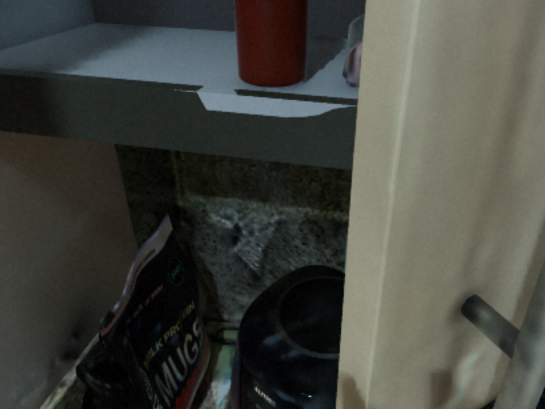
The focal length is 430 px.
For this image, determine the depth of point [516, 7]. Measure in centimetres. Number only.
9.6
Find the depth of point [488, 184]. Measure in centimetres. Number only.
12.7
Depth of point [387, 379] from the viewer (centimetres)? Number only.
15.7
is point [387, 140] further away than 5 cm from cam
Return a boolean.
True
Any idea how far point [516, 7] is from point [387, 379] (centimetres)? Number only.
12.6
